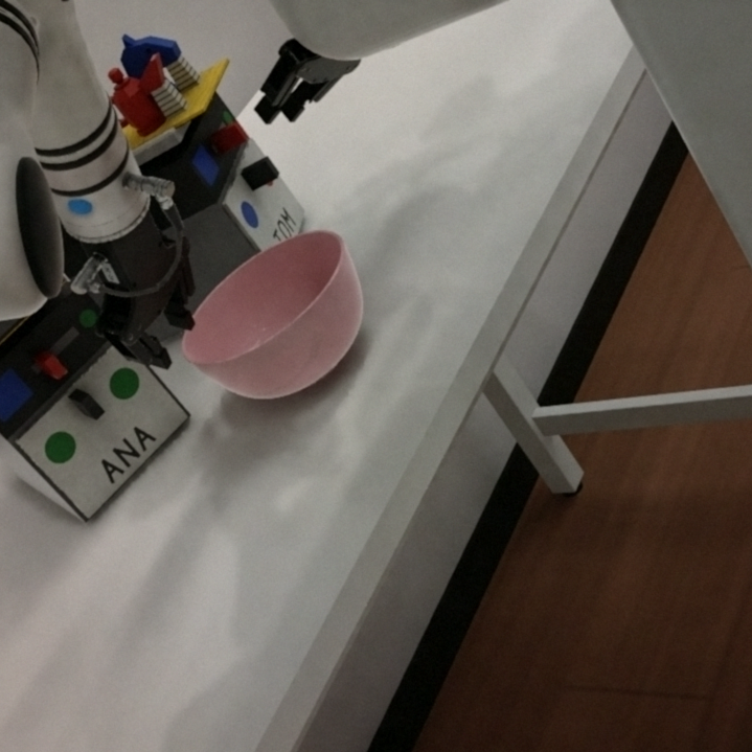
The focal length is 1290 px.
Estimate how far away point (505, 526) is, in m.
1.89
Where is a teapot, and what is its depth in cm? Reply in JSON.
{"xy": [143, 117], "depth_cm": 109.1}
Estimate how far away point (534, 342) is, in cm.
200.5
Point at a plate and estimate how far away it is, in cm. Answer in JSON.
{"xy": [209, 86], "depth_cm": 110.2}
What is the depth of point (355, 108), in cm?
137.8
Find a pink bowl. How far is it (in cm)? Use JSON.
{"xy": [290, 346], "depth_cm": 92.2}
